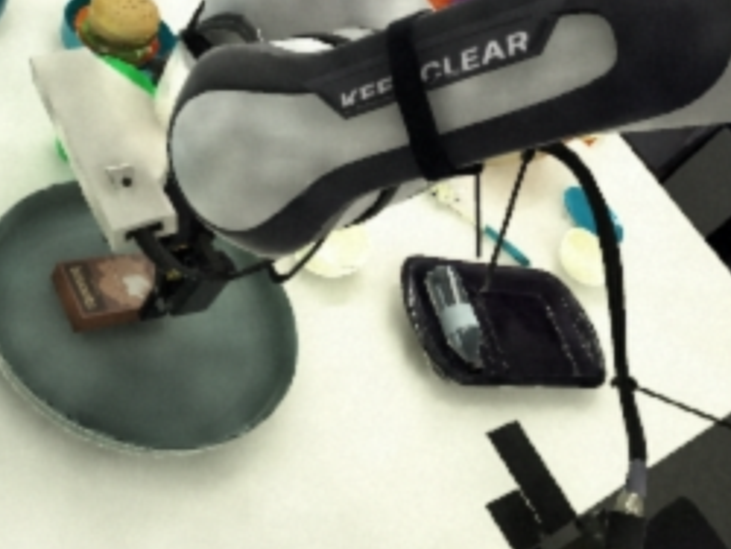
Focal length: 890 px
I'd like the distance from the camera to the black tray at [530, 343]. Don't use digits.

ninety-five centimetres

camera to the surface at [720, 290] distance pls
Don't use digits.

one hundred twenty-six centimetres

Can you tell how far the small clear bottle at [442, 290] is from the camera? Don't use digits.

eighty-nine centimetres

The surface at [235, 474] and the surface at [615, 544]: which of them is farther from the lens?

the surface at [235, 474]

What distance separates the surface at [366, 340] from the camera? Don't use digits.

eighty-three centimetres

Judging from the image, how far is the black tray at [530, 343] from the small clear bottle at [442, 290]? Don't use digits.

thirteen centimetres

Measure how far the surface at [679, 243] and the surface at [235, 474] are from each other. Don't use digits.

eighty-five centimetres

